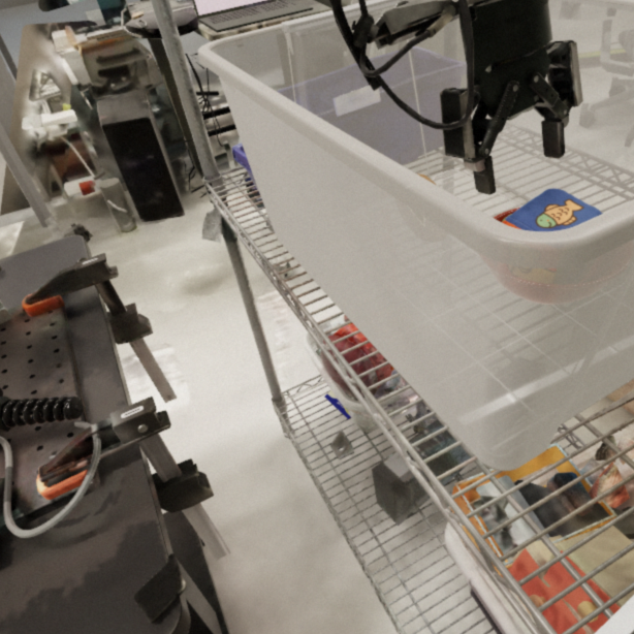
nearer item, the spot at (121,494) vs the spot at (85,406): The spot at (121,494)
nearer item, the spot at (306,462) vs the spot at (509,51): The spot at (509,51)
nearer item, the spot at (0,454) vs the spot at (612,522): The spot at (612,522)
range to the grey cable at pixel (22,534): 38.7 cm
